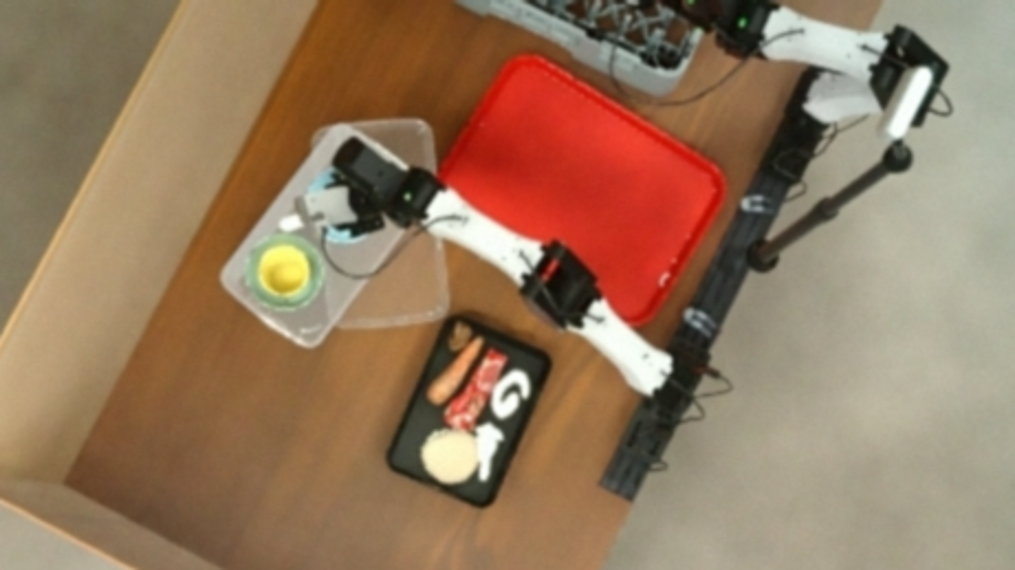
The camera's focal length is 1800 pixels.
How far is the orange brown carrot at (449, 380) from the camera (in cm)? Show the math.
Physical span ≈ 11.4 cm
Opposite edges: (431, 400), (479, 348)
Apparent span = √((479 − 431)² + (400 − 348)²) = 71 px
Depth = focal length × physical span / apparent span = 1800 × 11.4 / 71 = 289.0 cm
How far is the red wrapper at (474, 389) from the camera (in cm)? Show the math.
Physical span ≈ 13.1 cm
Opposite edges: (456, 426), (493, 352)
Apparent span = √((493 − 456)² + (426 − 352)²) = 83 px
Depth = focal length × physical span / apparent span = 1800 × 13.1 / 83 = 284.1 cm
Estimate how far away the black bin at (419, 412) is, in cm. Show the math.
Physical span ≈ 27.1 cm
Opposite edges: (434, 490), (503, 332)
Apparent span = √((503 − 434)² + (490 − 332)²) = 172 px
Depth = focal length × physical span / apparent span = 1800 × 27.1 / 172 = 283.6 cm
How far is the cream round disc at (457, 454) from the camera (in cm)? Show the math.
Physical span ≈ 8.4 cm
Opposite edges: (425, 460), (477, 451)
Apparent span = √((477 − 425)² + (460 − 451)²) = 53 px
Depth = focal length × physical span / apparent span = 1800 × 8.4 / 53 = 285.3 cm
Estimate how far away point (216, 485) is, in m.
2.804
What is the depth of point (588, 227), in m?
2.864
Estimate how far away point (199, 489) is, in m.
2.802
